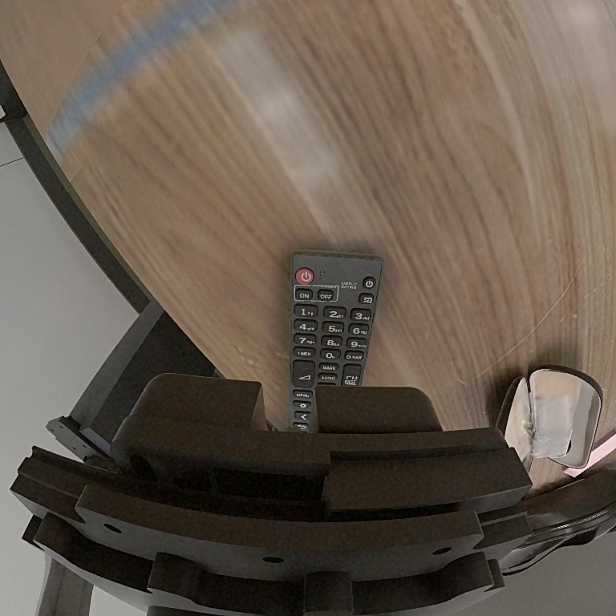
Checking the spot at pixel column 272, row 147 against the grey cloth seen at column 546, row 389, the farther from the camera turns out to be the grey cloth seen at column 546, row 389.
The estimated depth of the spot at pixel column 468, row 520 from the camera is 2.8 cm.
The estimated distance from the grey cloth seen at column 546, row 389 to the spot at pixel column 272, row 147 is 23.9 cm.
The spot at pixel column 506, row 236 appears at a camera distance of 14.1 cm.
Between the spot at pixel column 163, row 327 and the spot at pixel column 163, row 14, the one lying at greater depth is the spot at pixel column 163, row 327.
